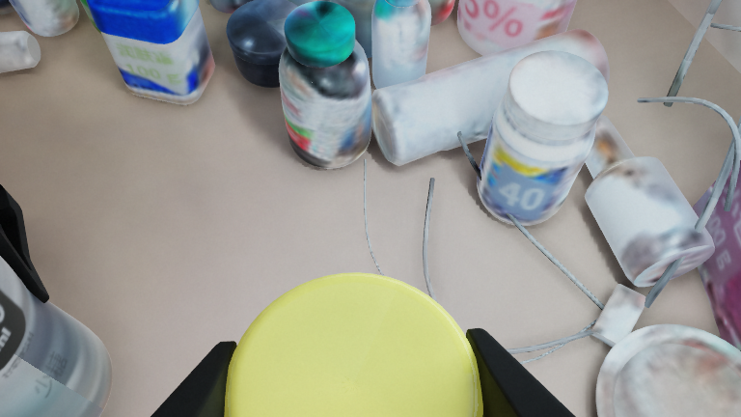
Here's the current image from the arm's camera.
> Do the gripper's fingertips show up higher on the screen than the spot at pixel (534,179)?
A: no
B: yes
A
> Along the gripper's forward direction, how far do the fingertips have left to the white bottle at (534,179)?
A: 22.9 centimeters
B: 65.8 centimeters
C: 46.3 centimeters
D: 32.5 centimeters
A
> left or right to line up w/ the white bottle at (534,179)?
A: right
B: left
A
